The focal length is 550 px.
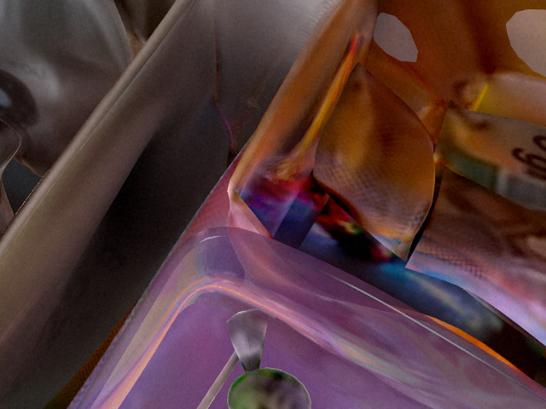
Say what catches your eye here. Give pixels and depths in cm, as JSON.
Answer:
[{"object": "lollipop", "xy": [296, 396], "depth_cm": 20.4}]

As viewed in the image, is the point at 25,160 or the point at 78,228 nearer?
the point at 78,228

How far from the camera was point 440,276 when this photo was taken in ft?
0.65

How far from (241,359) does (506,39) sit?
0.15 m

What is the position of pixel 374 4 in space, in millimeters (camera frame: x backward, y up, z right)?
(-198, 71, 36)

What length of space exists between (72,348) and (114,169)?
0.14 m

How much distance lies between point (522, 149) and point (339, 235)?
7.6cm

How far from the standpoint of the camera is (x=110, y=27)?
240mm

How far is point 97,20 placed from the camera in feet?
0.77

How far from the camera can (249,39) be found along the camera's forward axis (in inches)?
11.08

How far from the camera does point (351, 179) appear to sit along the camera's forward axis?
193 mm

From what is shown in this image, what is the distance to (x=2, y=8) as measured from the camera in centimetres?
23.7

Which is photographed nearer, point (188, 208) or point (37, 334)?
point (37, 334)

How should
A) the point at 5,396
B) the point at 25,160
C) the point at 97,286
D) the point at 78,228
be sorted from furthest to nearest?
the point at 97,286 → the point at 25,160 → the point at 5,396 → the point at 78,228

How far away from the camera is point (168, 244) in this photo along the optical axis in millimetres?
371

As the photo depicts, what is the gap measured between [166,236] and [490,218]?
21.4 cm

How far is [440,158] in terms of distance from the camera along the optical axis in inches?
9.29

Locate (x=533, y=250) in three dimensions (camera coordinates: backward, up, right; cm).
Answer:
(-20.7, -1.7, 9.5)
